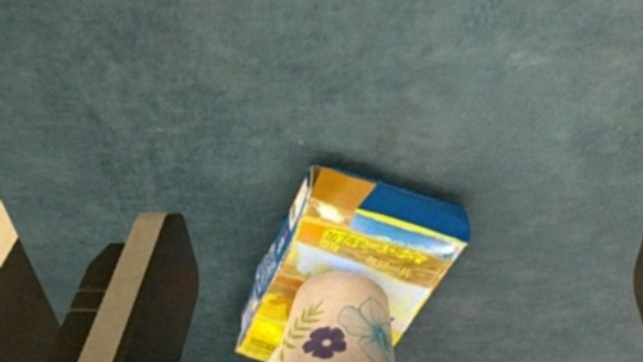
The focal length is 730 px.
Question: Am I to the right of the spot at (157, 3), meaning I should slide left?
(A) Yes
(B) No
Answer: (A) Yes

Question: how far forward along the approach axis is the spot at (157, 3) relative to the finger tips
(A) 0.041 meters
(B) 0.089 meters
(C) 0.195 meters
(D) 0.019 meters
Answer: (C) 0.195 meters

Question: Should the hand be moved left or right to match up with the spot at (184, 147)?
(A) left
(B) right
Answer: (A) left

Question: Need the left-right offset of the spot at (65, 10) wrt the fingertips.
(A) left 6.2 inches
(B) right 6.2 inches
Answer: (A) left 6.2 inches

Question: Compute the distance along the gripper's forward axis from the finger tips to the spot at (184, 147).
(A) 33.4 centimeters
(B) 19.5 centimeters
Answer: (B) 19.5 centimeters

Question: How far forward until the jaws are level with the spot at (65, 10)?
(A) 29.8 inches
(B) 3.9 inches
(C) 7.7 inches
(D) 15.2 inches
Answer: (C) 7.7 inches

